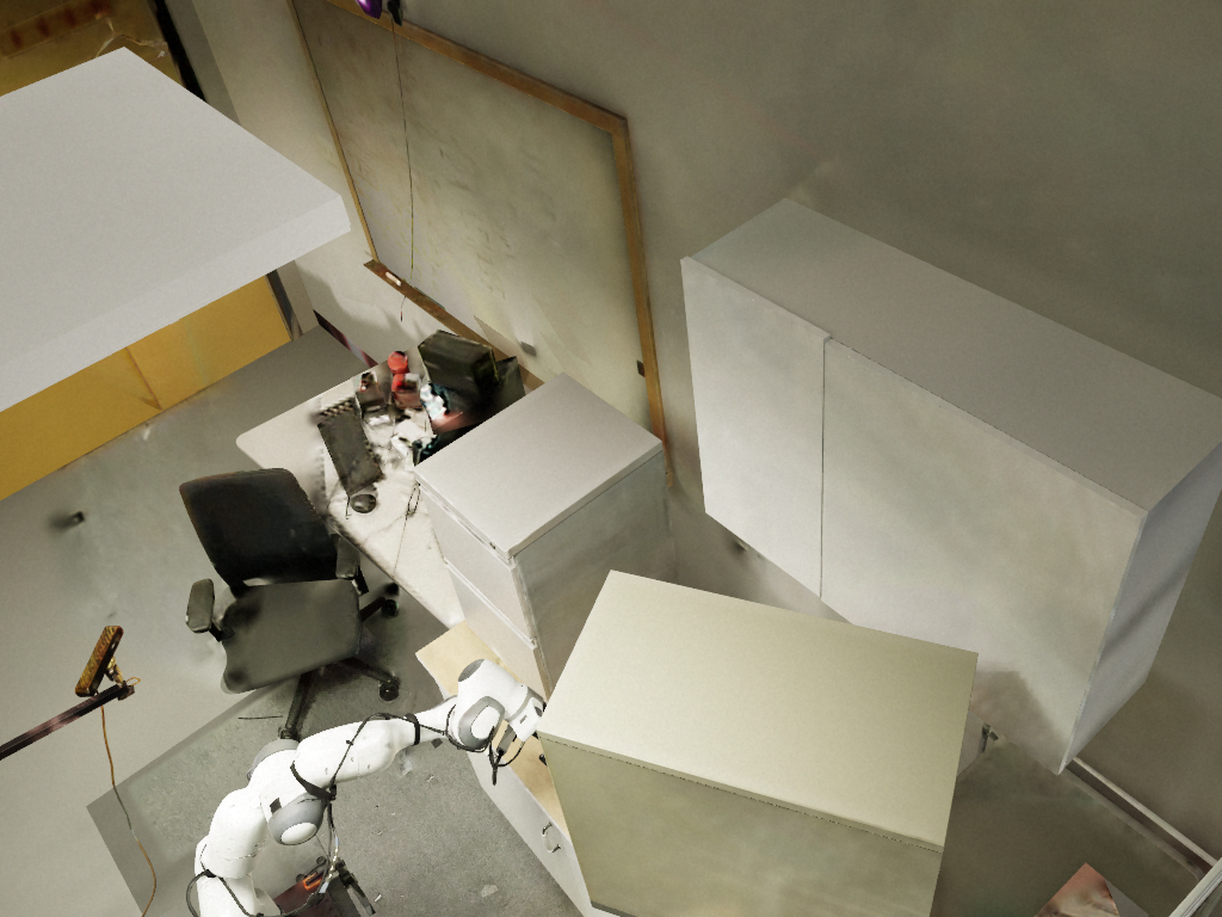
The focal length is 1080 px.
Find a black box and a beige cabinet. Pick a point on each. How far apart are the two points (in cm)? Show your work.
Black box: pixel (469, 369), depth ≈ 347.9 cm
Beige cabinet: pixel (732, 798), depth ≈ 185.2 cm
Gap across the image ≈ 109.2 cm
Depth gap = 347.9 − 185.2 = 162.7 cm
Distance = √(gap across the image² + depth gap²) = √(109.2² + 162.7²) = 195.9 cm
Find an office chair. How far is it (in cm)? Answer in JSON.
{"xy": [264, 529], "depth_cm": 365.8}
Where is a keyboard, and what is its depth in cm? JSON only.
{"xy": [349, 454], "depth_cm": 389.8}
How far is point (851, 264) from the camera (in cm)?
207.3
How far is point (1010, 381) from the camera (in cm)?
179.3
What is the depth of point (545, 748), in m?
1.98
